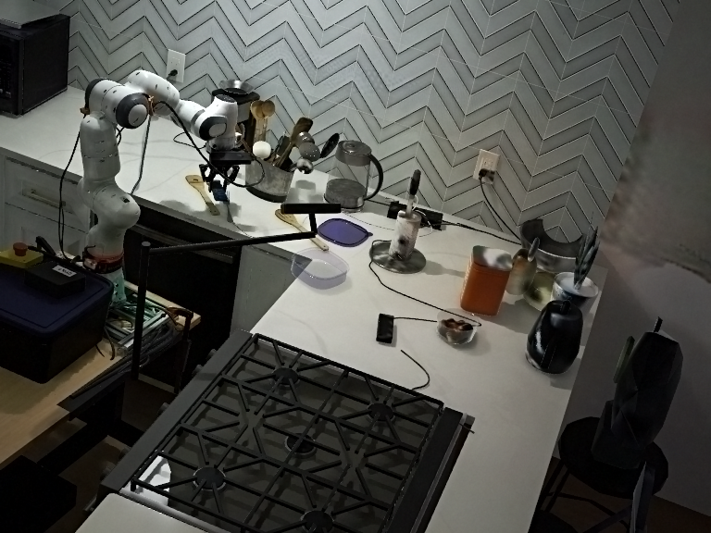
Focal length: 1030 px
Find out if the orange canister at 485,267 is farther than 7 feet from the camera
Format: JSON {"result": true}
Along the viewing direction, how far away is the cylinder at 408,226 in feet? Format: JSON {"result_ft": 11.4}
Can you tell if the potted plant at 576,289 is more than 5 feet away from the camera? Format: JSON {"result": true}
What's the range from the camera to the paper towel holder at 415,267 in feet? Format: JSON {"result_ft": 11.7}
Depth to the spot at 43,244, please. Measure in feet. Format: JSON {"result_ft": 11.5}
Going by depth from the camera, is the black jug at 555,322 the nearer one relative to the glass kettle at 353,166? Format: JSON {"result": true}
